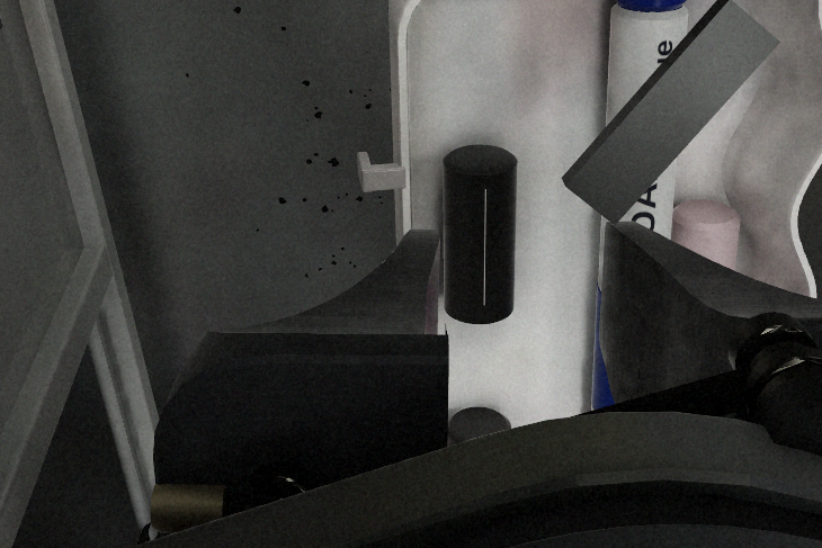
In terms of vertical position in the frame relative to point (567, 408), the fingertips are further up.
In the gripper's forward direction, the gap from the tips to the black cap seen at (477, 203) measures 5.8 cm.
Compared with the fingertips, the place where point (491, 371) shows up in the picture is lower.
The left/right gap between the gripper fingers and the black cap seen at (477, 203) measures 0.4 cm to the left.
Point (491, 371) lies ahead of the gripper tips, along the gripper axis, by 7.8 cm.
